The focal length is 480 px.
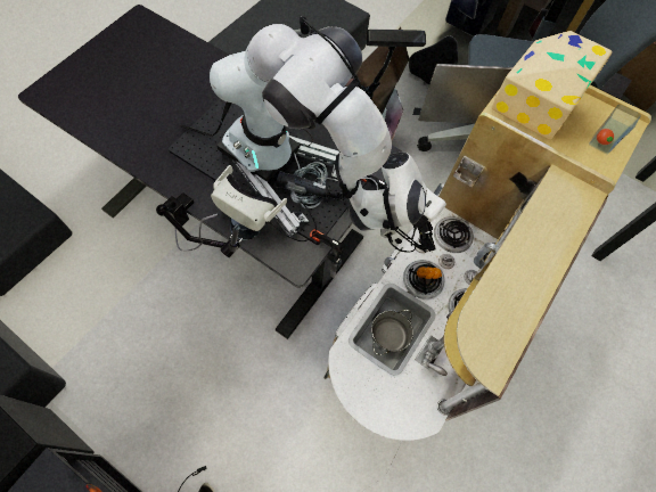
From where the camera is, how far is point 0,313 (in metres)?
2.015

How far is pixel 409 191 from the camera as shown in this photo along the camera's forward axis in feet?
3.727

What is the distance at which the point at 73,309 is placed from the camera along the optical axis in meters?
2.042

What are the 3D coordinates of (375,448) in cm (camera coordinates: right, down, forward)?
(18.3, 78.4, 186.8)

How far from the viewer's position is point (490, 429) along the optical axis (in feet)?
6.306

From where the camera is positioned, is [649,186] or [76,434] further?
[649,186]

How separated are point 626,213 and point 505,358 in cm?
179.4

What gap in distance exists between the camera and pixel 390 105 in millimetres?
2376

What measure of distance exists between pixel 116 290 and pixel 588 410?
80.39 inches

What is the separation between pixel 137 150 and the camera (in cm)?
156.8

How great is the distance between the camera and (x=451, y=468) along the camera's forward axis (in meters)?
1.852

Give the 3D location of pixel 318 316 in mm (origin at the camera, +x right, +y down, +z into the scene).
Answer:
(-43, 304, 2089)

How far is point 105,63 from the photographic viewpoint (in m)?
1.729

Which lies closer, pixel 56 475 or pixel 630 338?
pixel 56 475

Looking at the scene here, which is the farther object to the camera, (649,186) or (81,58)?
(649,186)

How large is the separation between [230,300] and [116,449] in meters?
0.717

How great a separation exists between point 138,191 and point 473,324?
70.19 inches
